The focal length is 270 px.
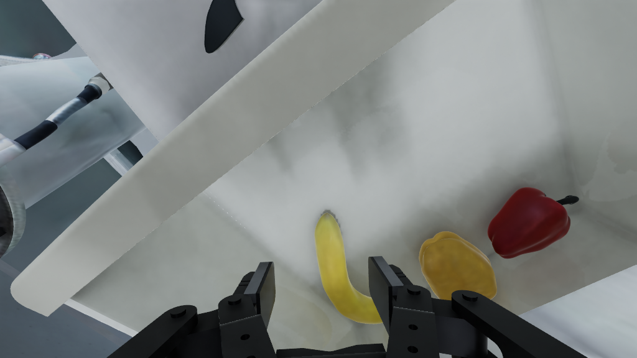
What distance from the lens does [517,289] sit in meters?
0.311

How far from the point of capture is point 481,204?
1.028 feet

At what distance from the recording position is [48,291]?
132 millimetres

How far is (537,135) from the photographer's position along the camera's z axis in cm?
27.8

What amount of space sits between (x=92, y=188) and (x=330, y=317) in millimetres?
1175

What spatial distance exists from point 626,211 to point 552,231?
8.0 cm

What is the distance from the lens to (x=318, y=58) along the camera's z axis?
9.5 cm

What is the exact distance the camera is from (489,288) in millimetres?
291

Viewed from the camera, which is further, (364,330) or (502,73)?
(364,330)

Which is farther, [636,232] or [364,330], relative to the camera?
[364,330]

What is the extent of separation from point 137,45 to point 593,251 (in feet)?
1.638

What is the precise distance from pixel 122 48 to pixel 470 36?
29.2 centimetres

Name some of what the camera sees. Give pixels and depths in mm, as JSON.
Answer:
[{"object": "red bell pepper", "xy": [532, 217], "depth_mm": 269}, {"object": "yellow banana", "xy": [328, 255], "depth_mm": 287}]

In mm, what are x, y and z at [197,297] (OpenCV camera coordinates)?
(-91, 89, 199)

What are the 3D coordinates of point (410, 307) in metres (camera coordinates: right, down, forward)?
(0.032, 0.045, 0.092)

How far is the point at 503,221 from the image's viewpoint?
0.967 feet

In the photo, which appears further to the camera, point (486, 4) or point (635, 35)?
point (486, 4)

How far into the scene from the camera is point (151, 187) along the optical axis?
11.2 centimetres
